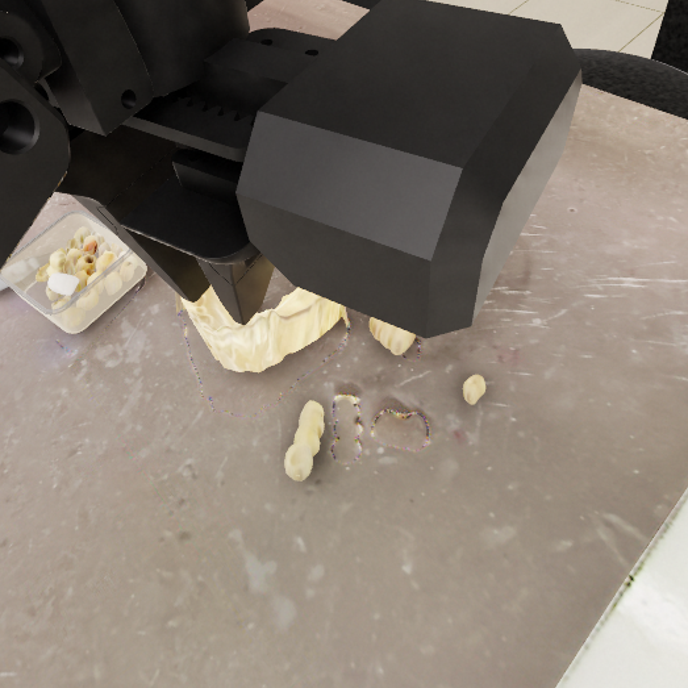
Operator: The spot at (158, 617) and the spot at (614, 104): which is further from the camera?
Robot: Probably the spot at (614, 104).
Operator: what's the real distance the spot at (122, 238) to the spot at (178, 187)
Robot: Around 5.4 cm.
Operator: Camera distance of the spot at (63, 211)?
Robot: About 30.3 cm from the camera.
